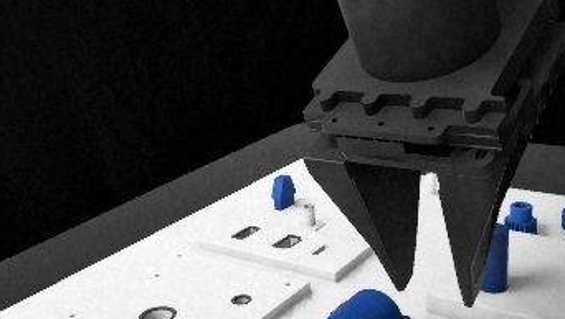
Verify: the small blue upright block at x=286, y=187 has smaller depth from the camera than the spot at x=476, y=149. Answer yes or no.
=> no
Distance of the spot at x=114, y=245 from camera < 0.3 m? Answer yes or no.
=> no
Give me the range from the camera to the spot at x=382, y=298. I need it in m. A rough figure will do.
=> approx. 0.37 m
